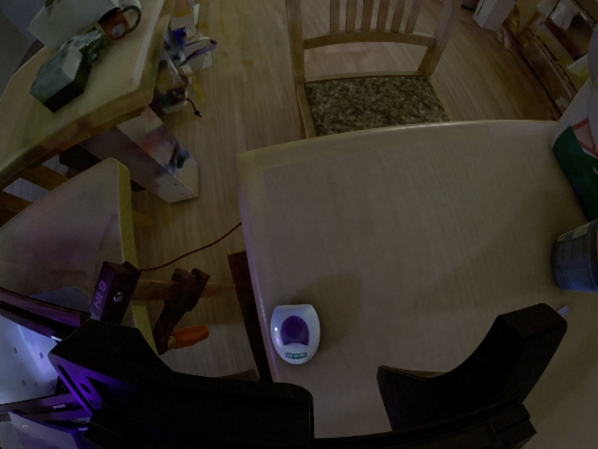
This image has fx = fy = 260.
- the depth at the chair near (345, 95)?
1) 1.051 m 2) 0.665 m
- 2)
- the depth at the surface at (505, 211)?
1) 0.224 m 2) 0.109 m 3) 0.459 m 4) 0.053 m
- 1)
- the depth at the reddish-brown mug near (121, 26)?
1) 0.491 m 2) 0.334 m 3) 0.228 m 4) 0.155 m
- 2)
- the depth at the green packet near (98, 48)?
1) 0.225 m 2) 0.334 m
- 2)
- the depth at the box near (51, 77)?
1) 0.102 m 2) 0.162 m 3) 0.256 m
- 3)
- the depth at the surface at (440, 195)?
1) 0.230 m 2) 1.316 m 3) 0.412 m 4) 0.736 m
- 1)
- the depth at the surface at (178, 185)?
1) 0.904 m 2) 0.445 m
- 1)
- Depth estimate for the surface at (35, 107), please.
1) 0.344 m 2) 0.203 m
- 1)
